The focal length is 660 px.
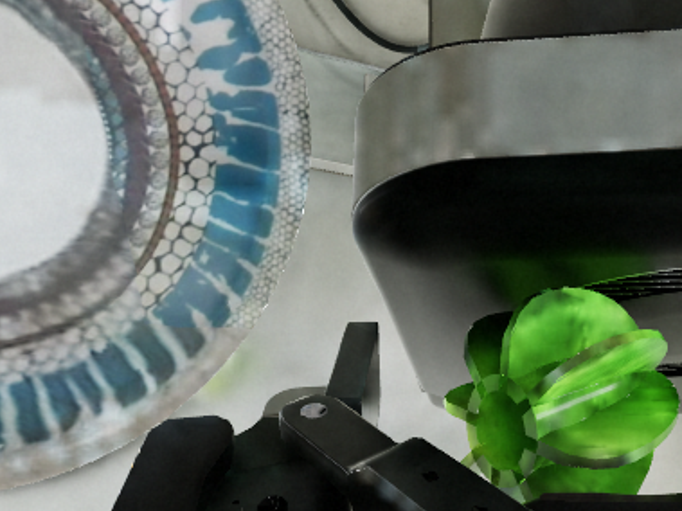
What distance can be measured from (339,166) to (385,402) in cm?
20.7

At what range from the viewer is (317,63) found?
60.6 centimetres

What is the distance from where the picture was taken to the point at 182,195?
453mm

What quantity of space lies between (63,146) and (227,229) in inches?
4.38

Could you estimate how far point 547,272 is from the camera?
0.464 feet

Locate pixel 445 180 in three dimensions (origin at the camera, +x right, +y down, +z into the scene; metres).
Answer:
(0.020, -0.014, 0.123)

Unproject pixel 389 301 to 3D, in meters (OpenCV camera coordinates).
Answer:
(0.013, 0.013, 0.178)

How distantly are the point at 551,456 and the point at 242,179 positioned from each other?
0.365 m

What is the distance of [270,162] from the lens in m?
0.462

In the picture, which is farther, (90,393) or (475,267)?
(90,393)

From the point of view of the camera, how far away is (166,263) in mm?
456

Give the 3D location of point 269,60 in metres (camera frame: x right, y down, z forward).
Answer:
(-0.046, -0.128, 0.448)

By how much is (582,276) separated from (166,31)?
368 millimetres

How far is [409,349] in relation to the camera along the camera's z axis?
0.225 meters

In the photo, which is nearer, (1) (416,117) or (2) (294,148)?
(1) (416,117)

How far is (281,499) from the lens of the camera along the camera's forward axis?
11.2cm

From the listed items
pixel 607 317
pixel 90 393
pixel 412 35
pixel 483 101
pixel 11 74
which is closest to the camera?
pixel 483 101

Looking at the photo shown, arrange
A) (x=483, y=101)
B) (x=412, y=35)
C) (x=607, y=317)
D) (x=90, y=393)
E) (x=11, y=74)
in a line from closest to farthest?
(x=483, y=101) → (x=607, y=317) → (x=11, y=74) → (x=90, y=393) → (x=412, y=35)

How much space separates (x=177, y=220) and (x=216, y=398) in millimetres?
139

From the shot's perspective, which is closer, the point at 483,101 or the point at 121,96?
the point at 483,101

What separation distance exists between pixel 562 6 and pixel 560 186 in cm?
7.9

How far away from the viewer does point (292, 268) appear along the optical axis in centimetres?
55.2

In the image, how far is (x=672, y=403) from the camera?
0.138 m
